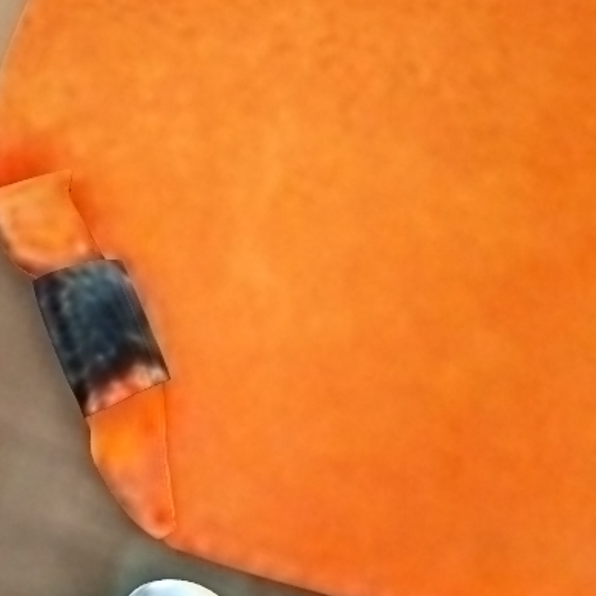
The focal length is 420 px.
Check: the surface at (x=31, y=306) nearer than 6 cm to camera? no
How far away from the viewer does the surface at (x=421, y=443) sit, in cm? 10.5 cm
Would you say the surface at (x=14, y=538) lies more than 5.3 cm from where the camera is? yes
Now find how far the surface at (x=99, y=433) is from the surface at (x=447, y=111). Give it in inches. 4.5 in
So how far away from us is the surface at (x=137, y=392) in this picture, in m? 0.083 m
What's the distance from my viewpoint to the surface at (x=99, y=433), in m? 0.079 m
